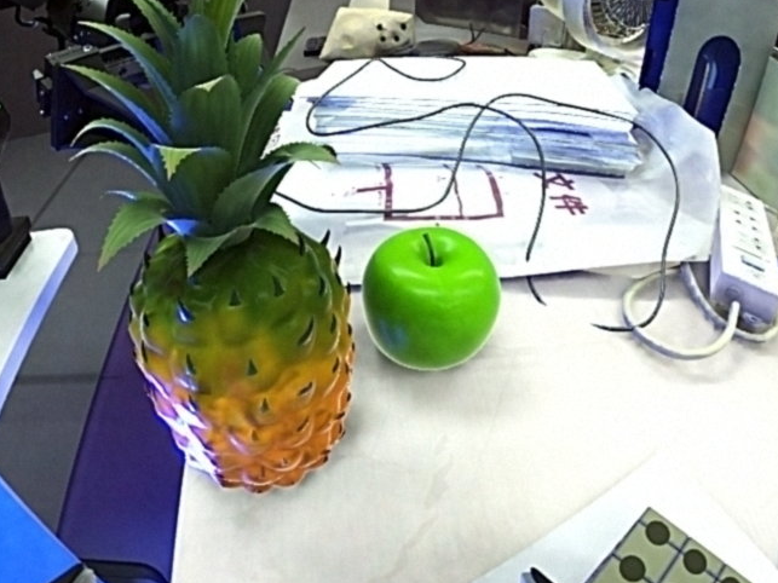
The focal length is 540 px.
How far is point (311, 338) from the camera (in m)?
0.196
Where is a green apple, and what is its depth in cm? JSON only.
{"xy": [413, 295], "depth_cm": 26.5}
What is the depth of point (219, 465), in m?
0.216
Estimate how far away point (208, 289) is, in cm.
17.8
